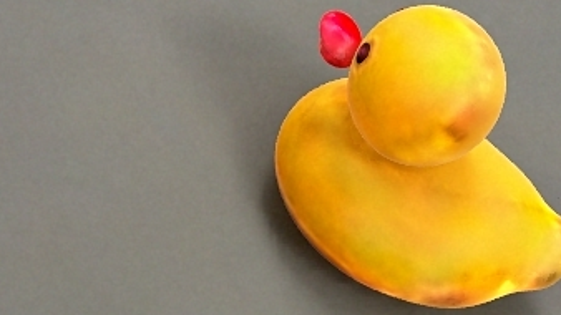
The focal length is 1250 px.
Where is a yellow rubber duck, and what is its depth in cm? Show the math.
Location: (482, 236)
Opposite edges: (344, 13), (465, 306)
Apparent size = sqrt((465 - 344)**2 + (306 - 13)**2) = 317 px
Actual size ~ 8.1 cm
Distance = focal length * actual size / apparent size = 1250 * 8.1 / 317 = 31.9 cm
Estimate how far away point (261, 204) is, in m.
0.337
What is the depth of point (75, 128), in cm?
32.6
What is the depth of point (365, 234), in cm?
31.5
